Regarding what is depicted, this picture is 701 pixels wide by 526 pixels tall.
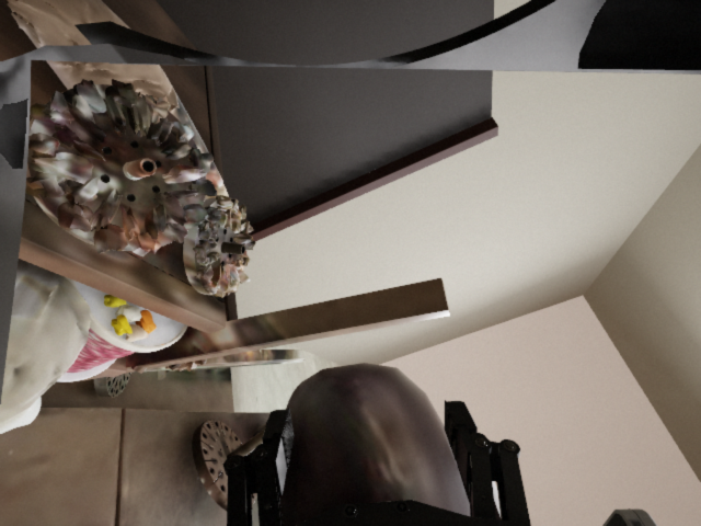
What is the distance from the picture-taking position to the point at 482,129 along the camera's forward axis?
2.854 ft

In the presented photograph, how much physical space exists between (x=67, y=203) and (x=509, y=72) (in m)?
1.293

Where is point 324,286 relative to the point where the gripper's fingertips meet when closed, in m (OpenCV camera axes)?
(-0.165, 0.071, 1.987)

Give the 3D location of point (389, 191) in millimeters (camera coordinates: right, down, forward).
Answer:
(167, -308, 1519)

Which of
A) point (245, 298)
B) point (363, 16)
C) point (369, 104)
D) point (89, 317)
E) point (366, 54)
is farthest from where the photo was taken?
point (245, 298)

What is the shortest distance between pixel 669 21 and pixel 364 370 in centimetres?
21.1

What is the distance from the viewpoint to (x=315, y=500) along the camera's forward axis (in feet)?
0.479

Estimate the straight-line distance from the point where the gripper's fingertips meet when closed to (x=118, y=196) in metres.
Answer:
0.227

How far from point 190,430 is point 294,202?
615mm

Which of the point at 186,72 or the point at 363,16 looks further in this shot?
the point at 363,16

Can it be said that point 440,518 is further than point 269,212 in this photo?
No

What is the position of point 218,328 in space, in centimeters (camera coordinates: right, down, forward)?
(-13.5, 6.6, 36.0)

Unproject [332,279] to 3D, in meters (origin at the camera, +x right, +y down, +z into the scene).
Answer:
(-0.108, 0.101, 2.106)

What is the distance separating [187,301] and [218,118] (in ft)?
1.664

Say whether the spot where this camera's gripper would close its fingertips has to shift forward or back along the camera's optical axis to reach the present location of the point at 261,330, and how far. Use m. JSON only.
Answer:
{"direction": "forward", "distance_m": 0.179}

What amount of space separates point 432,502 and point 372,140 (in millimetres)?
807

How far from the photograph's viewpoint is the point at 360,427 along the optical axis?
16.6cm

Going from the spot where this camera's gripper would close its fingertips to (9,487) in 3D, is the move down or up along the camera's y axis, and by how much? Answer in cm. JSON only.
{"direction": "down", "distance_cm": 12.6}

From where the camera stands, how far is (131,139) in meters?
0.264

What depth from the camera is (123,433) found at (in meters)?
0.429

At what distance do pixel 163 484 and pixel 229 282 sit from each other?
11.91 inches

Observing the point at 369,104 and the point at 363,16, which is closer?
the point at 363,16

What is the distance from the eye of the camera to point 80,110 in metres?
0.231

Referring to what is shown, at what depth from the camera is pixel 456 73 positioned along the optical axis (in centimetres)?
75.1

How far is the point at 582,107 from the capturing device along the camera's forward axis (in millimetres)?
1375

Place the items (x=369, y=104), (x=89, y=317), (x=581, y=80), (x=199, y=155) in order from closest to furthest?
(x=89, y=317), (x=199, y=155), (x=369, y=104), (x=581, y=80)

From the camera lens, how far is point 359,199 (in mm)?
1520
